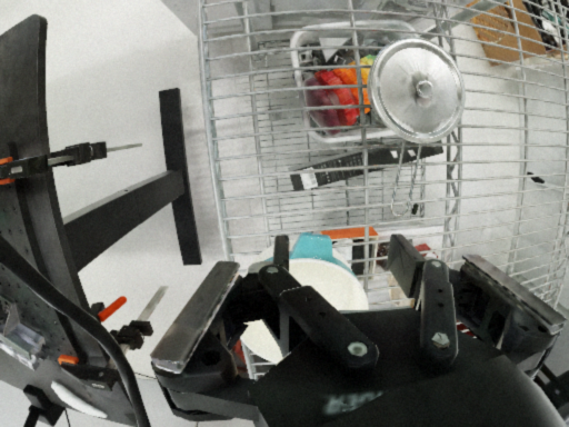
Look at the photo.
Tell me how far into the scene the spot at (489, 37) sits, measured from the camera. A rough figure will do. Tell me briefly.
The camera is 31 inches from the spot at (489, 37).
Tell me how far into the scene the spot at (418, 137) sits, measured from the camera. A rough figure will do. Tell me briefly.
The camera is 9 inches from the spot at (418, 137).
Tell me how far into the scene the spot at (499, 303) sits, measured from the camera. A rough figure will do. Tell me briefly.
The camera is 4 inches from the spot at (499, 303).
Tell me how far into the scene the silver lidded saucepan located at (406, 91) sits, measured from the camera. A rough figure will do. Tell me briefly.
The camera is 9 inches from the silver lidded saucepan located at (406, 91).
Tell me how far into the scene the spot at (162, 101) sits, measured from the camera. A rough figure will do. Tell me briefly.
The camera is 33 inches from the spot at (162, 101).
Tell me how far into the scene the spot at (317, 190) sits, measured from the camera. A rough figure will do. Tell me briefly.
The camera is 11 inches from the spot at (317, 190).
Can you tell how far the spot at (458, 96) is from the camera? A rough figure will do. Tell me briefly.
Around 9 inches.
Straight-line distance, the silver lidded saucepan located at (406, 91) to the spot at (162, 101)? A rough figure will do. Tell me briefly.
Approximately 32 inches.
